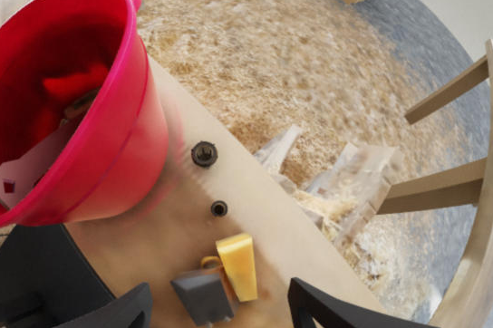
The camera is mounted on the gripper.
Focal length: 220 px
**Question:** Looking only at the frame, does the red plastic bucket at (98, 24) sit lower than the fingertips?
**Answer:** No.

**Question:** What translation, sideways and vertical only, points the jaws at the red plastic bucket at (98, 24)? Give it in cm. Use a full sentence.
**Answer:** Move 6.7 centimetres to the left and 13.7 centimetres up to align with the red plastic bucket at (98, 24).

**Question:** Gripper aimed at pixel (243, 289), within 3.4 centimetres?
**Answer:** yes

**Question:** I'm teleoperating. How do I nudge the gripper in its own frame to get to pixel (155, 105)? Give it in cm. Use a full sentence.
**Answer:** Shift 2.9 centimetres to the left, 8.7 centimetres up and 2.0 centimetres forward.

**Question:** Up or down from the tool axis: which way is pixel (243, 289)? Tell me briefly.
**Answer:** Move down.

